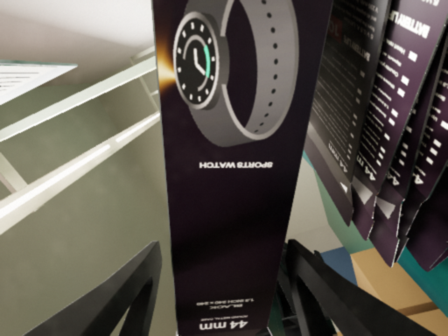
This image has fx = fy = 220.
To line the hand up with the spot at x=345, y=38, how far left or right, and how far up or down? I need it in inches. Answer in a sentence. It needs 1.6 inches right and 3.4 inches up.
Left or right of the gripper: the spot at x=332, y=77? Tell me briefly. Right, as far as I can tell.
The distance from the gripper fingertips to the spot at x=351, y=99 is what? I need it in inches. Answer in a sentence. It's 3.3 inches.
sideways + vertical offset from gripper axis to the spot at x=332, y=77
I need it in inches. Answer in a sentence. You'd move 1.8 inches right and 2.9 inches up.
